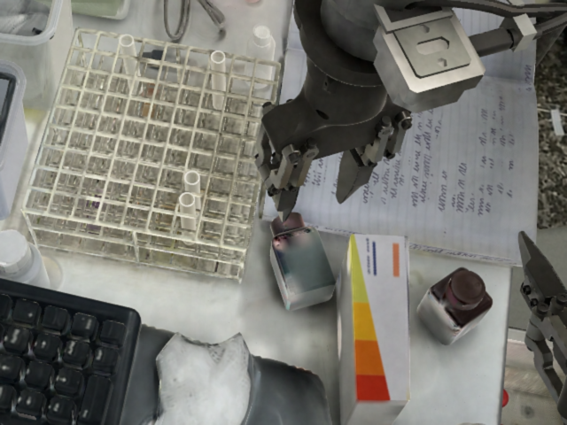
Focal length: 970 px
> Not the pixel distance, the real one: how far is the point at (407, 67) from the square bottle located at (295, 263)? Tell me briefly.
Around 31.7cm.
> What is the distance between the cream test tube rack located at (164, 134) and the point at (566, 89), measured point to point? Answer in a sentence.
They're about 135.1cm apart.
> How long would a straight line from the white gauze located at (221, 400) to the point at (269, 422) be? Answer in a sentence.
I'd say 5.6cm.
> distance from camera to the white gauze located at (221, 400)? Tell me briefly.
Depth: 62.1cm.
